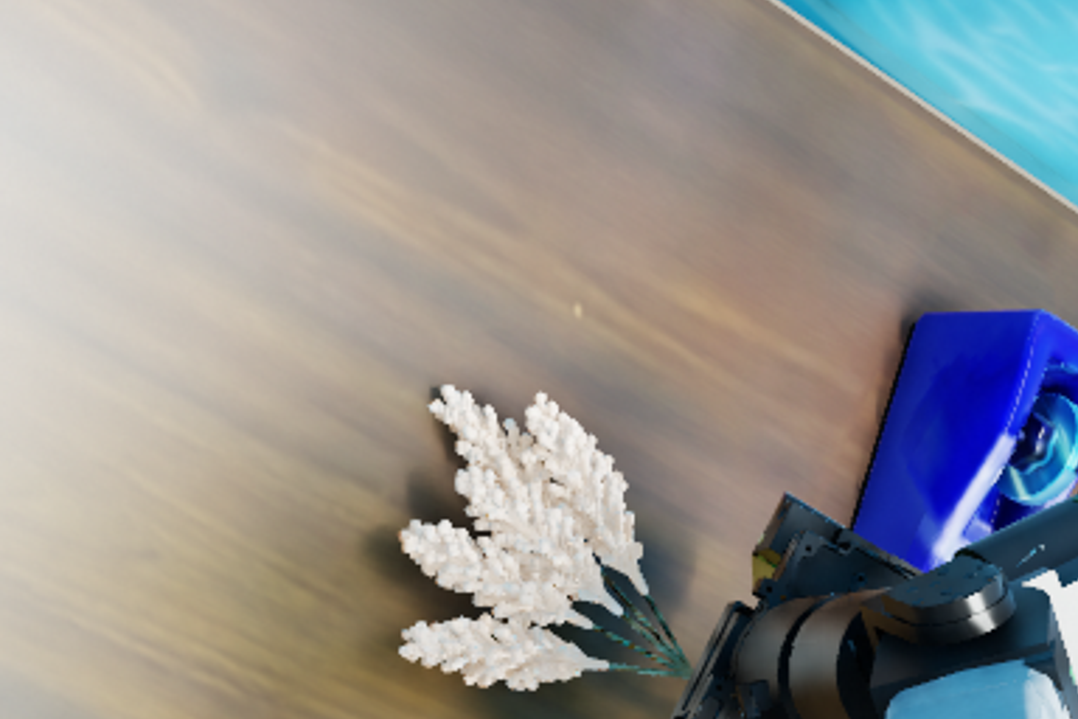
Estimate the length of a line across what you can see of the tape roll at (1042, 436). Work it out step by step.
Real span ≈ 4.5 cm
Edge pixels: (1022, 505), (1072, 404)
Span in the image = √((1072 − 1022)² + (505 − 404)²) = 113 px
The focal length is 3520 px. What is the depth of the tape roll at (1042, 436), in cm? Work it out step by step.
Depth = focal length × real span ÷ span in the image = 3520 × 4.5 ÷ 113 = 140.2 cm
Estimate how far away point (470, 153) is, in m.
1.314
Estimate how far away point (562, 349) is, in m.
1.347
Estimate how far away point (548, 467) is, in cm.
130.4
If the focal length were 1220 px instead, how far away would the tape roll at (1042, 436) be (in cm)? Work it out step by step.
Depth = focal length × real span ÷ span in the image = 1220 × 4.5 ÷ 113 = 48.6 cm
